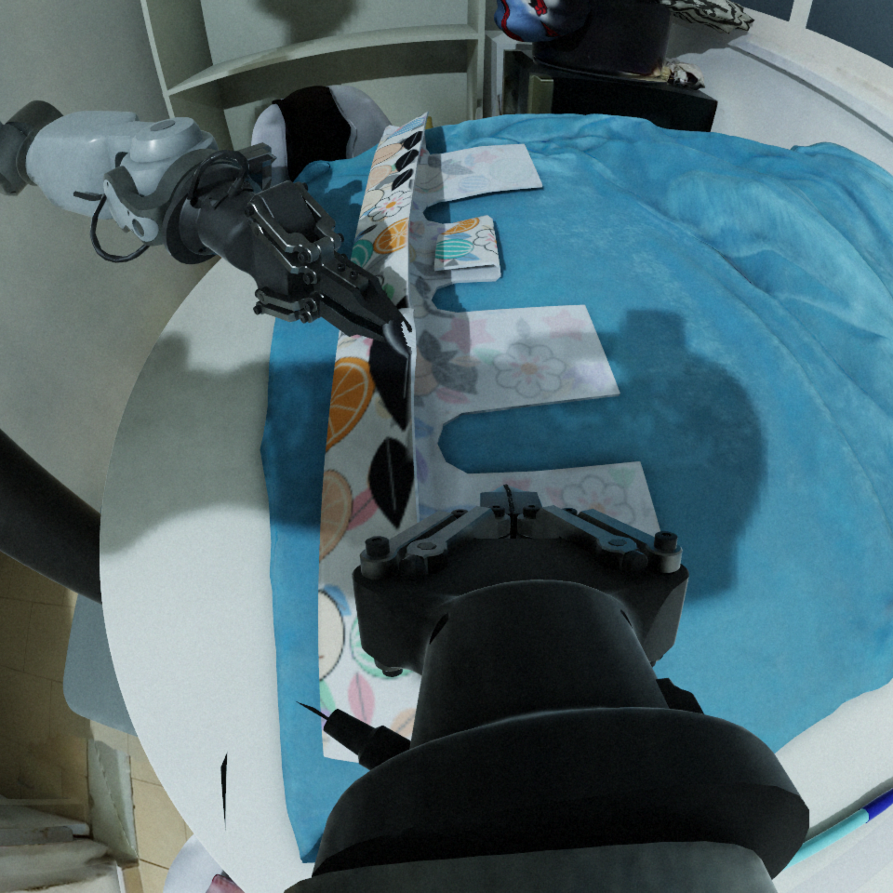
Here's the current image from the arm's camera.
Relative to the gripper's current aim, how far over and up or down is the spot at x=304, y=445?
left: 127 mm; up: 11 mm
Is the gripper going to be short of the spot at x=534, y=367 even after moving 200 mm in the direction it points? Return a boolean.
false
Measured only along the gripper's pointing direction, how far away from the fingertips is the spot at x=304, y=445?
~57 mm
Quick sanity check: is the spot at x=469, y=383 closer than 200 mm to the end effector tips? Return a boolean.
true
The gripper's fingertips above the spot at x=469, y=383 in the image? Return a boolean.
false
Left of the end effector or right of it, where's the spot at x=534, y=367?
right
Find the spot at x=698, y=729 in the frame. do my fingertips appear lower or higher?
higher
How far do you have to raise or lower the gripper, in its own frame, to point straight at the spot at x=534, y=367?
up: 56 mm
